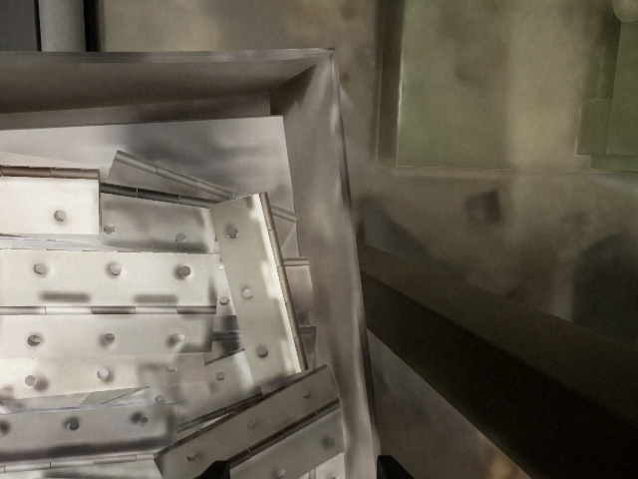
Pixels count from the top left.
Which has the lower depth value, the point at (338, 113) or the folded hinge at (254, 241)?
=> the point at (338, 113)
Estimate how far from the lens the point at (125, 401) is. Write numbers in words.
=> one hundred ninety-one millimetres
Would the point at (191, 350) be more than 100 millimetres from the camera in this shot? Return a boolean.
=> true
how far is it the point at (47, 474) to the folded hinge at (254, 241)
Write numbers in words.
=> one hundred twelve millimetres
